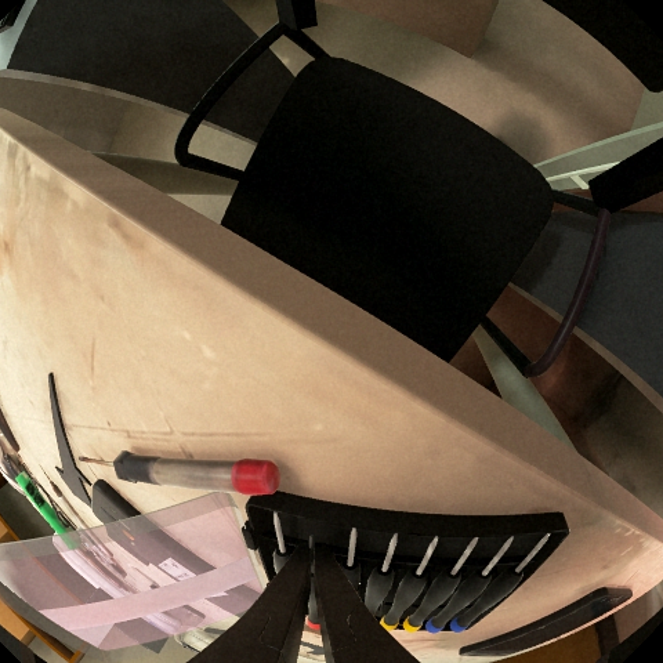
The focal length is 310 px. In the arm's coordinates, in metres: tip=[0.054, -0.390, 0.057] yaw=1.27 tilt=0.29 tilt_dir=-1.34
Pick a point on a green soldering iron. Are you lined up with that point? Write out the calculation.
Green soldering iron: at (32, 493)
Going straight down, the gripper lands at: (319, 531)
Offset right in the image ≈ -0.403 m
Offset up in the image ≈ -0.189 m, ignoring height (the point only appears above the landing spot because of the viewpoint)
Image right, in the arm's axes = (cos(yaw), sin(yaw)) = (cos(1.27), sin(1.27)) = (0.296, 0.955)
Image up, in the arm's axes = (-sin(yaw), cos(yaw)) = (-0.955, 0.296)
Move = offset right × image right + offset up × image up = -0.403 × (0.296, 0.955) + (-0.189) × (-0.955, 0.296) = (0.061, -0.441) m
Target = tip + move = (0.054, -0.390) + (0.061, -0.441) = (0.115, -0.831) m
Distance to move = √(0.061² + (-0.441)²) = 0.445 m
Lined up (within 0.02 m)? 0.445 ≥ 0.02, so no
